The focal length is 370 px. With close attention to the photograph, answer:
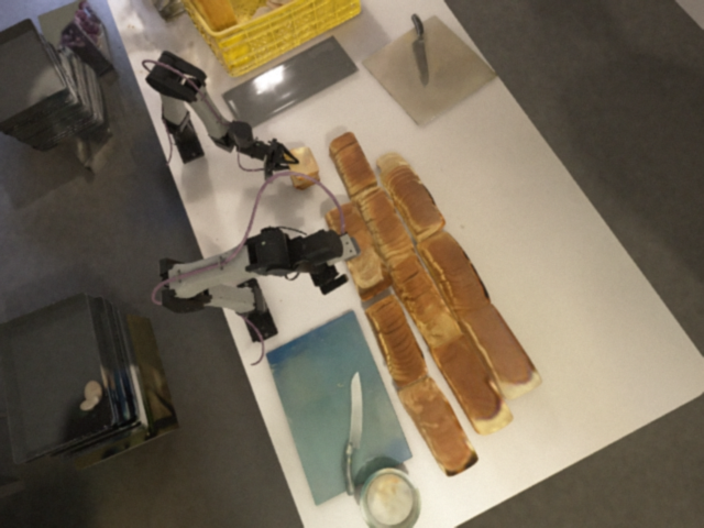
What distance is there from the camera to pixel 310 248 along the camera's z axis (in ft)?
2.29

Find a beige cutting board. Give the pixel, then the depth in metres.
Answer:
[448, 63], 1.410 metres

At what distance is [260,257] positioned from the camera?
2.224ft

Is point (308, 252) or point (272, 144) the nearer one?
point (308, 252)

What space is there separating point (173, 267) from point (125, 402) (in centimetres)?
119.6

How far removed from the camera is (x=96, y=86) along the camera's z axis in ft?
7.57

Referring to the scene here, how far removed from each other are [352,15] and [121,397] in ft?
6.21

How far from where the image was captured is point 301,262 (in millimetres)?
729

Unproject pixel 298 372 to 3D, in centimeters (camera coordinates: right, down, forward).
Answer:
(-16.2, 33.0, 112.8)

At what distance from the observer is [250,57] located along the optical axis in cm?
140.8

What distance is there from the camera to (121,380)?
160.4cm

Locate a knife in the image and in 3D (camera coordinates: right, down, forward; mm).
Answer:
[354,388], at (8, 370, 1099)

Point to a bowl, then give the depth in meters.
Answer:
(410, 520), 0.970 meters

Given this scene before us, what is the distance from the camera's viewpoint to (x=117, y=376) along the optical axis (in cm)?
165.9

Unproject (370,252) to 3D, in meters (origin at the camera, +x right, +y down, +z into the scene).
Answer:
(0.056, -0.036, 1.150)

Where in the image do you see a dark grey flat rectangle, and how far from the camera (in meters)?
[306,73], 1.417 meters

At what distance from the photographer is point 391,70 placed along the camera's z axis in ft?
4.63

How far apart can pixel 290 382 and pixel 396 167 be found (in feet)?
2.50

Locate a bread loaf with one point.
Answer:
(444,431)

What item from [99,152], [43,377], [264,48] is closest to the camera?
[264,48]

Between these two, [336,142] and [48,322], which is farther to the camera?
[48,322]

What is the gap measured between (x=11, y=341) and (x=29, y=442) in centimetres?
43.5

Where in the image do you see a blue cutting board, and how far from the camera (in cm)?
(327, 349), 114.0 cm
